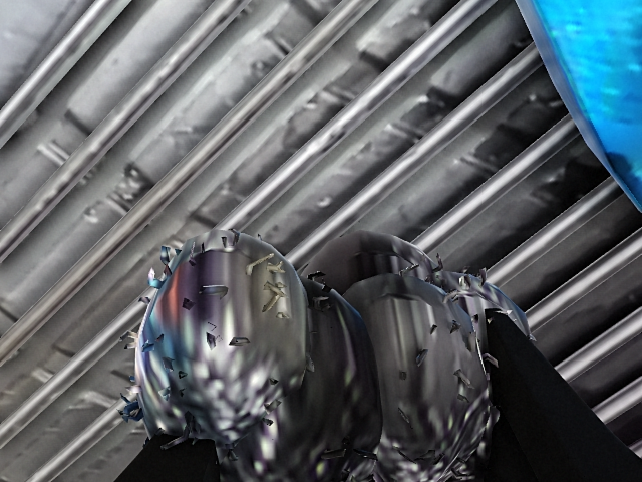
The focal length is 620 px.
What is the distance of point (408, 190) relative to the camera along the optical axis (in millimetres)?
170

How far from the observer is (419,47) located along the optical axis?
0.15m

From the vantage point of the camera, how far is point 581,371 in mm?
180

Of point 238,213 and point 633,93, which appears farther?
point 238,213

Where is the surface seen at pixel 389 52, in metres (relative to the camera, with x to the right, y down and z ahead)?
(0.017, -0.048, 0.157)

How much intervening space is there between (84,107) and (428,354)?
0.391 ft

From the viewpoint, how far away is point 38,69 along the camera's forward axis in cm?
15.1

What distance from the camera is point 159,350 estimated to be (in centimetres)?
7.1

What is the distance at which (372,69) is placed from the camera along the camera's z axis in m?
0.16

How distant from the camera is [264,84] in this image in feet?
0.50

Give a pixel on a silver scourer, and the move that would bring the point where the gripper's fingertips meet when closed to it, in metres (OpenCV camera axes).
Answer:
(229, 353), offset (-0.018, -0.003, -0.040)

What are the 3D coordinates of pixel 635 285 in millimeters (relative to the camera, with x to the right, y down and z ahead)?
(92, 13, 181)

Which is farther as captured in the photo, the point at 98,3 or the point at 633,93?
the point at 98,3

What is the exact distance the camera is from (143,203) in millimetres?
162

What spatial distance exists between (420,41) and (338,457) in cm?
10.5

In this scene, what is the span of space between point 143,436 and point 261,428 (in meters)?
0.14

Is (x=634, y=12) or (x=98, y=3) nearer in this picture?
(x=634, y=12)

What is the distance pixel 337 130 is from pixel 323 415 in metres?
0.09
